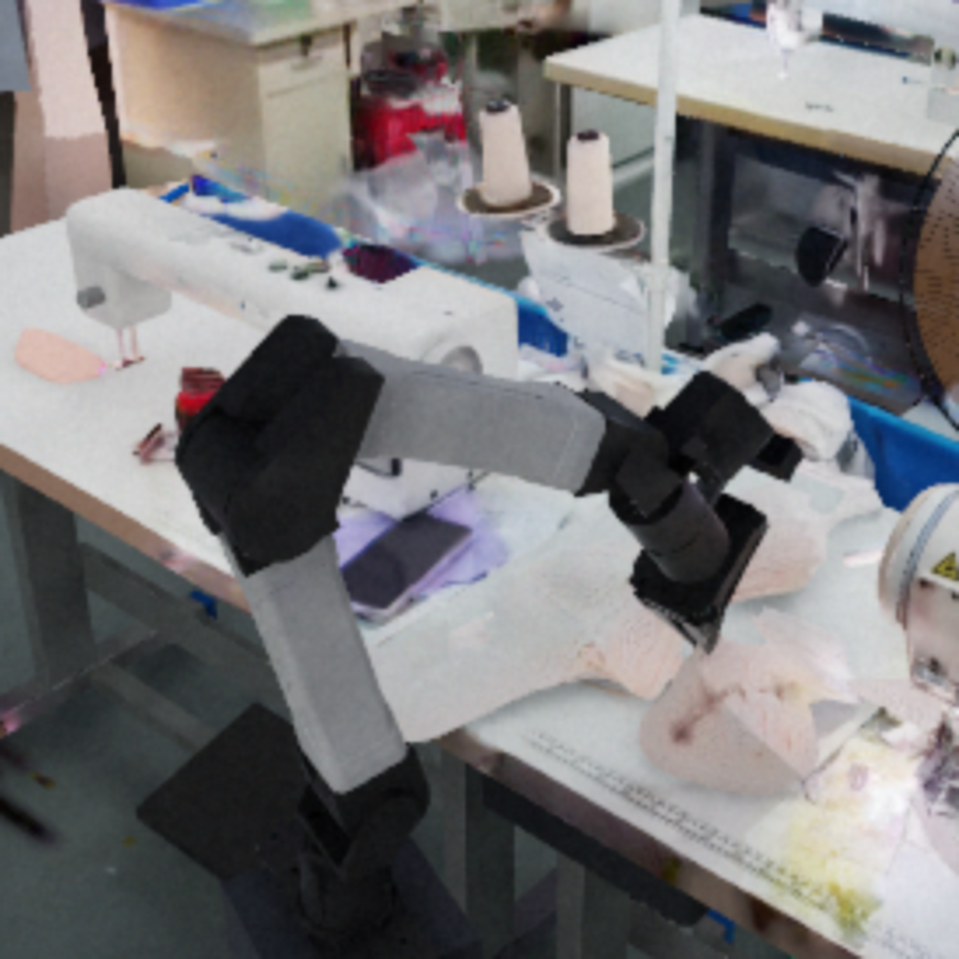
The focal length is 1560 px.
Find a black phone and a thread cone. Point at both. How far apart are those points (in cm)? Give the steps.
Black phone: pixel (421, 558), depth ≈ 148.2 cm
Thread cone: pixel (502, 173), depth ≈ 175.1 cm
Offset across the image ≈ 41.8 cm
Depth offset = 175.1 − 148.2 = 26.9 cm
Straight-line distance = √(offset across the image² + depth offset²) = √(41.8² + 26.9²) = 49.7 cm
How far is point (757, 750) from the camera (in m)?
1.220
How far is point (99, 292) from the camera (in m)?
1.737
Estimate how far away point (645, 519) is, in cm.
107.4
